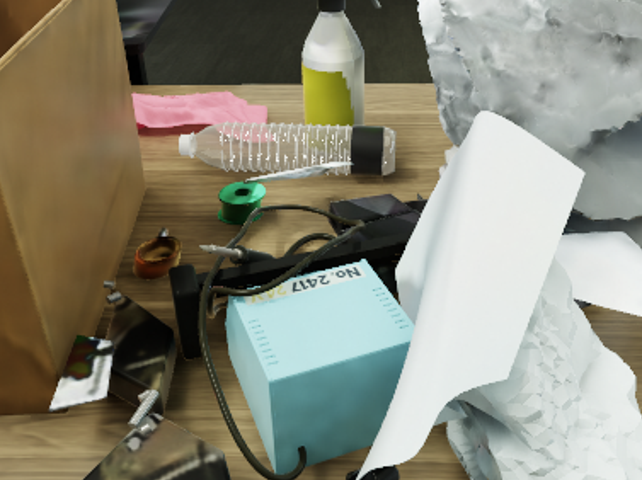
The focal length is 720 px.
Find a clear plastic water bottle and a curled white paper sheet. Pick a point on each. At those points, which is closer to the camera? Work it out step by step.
Clear plastic water bottle: pixel (344, 147), depth ≈ 84.3 cm
Curled white paper sheet: pixel (484, 297), depth ≈ 43.6 cm
Depths: 43.6 < 84.3
Answer: curled white paper sheet
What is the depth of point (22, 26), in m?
0.744
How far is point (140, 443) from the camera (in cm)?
48.8
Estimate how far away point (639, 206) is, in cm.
62.5
